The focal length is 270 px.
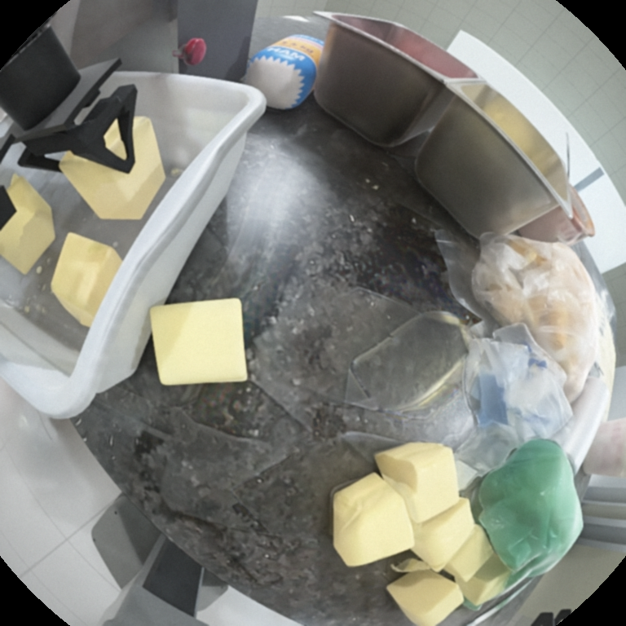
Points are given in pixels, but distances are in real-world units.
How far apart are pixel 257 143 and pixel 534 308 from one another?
0.542 meters

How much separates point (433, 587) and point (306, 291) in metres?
0.442

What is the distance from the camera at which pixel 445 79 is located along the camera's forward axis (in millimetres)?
252

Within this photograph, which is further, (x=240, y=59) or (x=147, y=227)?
(x=240, y=59)

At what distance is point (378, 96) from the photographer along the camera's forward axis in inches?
13.51

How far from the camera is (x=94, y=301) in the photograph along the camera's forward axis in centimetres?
18.6

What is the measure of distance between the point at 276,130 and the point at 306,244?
0.815 feet

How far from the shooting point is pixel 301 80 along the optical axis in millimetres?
351

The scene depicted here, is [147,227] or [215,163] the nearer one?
[147,227]

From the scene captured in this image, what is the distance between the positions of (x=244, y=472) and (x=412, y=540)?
0.196 m

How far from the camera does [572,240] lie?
440mm

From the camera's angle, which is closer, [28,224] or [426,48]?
[28,224]

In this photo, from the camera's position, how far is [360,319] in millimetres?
344

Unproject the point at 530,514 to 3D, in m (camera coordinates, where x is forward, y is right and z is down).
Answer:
(0.195, 0.271, 0.252)

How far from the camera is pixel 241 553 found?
22.4 centimetres

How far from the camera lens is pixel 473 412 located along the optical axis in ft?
1.150

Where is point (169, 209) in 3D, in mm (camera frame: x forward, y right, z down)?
(157, -96, -70)
